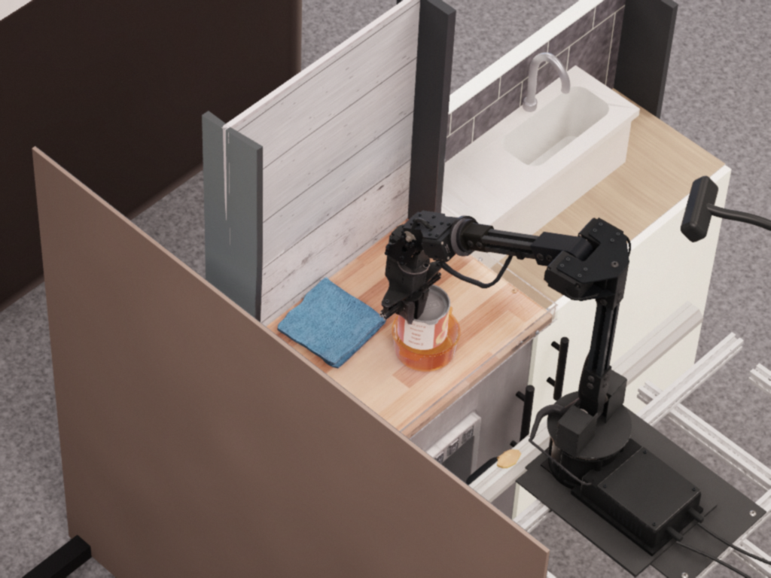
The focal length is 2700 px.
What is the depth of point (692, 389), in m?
3.475
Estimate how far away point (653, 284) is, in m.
3.899
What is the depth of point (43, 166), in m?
3.371
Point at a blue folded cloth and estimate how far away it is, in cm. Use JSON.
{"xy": [338, 311], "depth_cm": 351.3}
